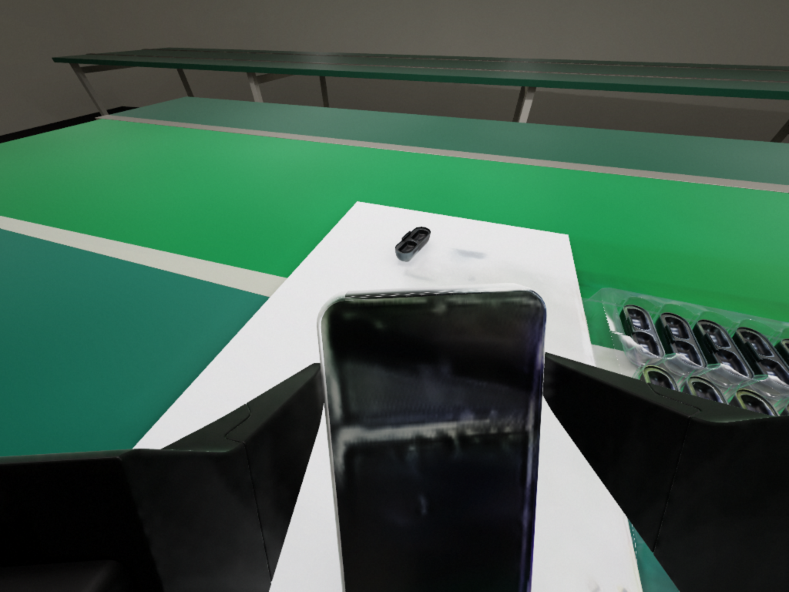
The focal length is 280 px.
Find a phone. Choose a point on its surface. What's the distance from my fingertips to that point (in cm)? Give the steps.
Where the fingertips would meet: pixel (425, 371), depth: about 10.9 cm
Phone: pixel (390, 400), depth: about 10.0 cm
Forward = object depth - fingertip depth = 10.0 - 10.9 = -0.9 cm
Right of the fingertips: about -1.3 cm
Down from the fingertips: about 0.8 cm
Straight-line distance = sqrt(forward^2 + right^2 + down^2) = sqrt((-0.9)^2 + (-1.3)^2 + 0.8^2) = 1.8 cm
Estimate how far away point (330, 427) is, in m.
0.101
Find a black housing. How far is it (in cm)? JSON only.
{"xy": [421, 238], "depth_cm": 37.1}
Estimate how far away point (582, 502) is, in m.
0.177
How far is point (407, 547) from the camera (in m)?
0.111
